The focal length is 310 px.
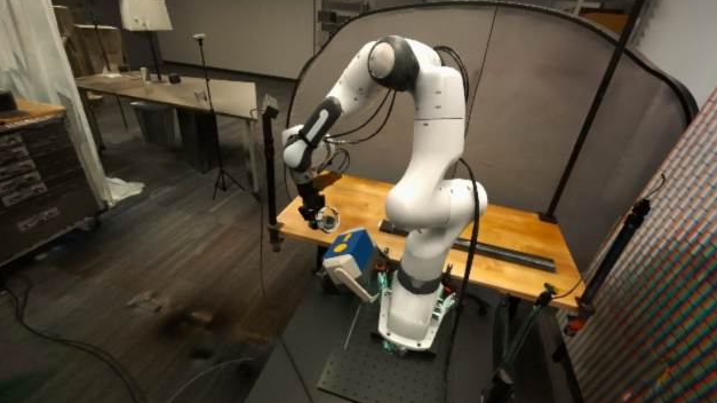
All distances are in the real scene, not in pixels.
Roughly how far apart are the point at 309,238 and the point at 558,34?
4.296 ft

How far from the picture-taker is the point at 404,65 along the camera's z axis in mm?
640

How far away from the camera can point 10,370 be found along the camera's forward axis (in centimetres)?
141.9

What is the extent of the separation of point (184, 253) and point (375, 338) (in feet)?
5.98

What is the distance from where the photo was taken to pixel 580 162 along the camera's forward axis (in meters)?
1.46

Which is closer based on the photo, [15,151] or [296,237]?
[296,237]

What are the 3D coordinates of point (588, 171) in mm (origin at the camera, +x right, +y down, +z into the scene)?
(1074, -142, 1467)

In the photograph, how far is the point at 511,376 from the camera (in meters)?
0.66

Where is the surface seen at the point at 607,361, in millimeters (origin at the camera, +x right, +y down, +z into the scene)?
(1006, 645, 1267)

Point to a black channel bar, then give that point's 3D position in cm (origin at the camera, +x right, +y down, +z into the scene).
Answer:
(526, 261), at (62.9, 22.5, 117.6)

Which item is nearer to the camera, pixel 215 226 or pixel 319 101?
pixel 319 101

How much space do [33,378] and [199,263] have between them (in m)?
0.88

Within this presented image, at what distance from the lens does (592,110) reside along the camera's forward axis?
1234 mm

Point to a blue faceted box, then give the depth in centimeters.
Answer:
[348, 247], 82.5 centimeters

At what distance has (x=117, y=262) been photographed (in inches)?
80.48

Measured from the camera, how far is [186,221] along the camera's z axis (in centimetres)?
248.8

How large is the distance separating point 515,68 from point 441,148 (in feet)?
3.32

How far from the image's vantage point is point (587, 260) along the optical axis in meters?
1.66

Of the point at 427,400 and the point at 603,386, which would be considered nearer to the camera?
the point at 427,400
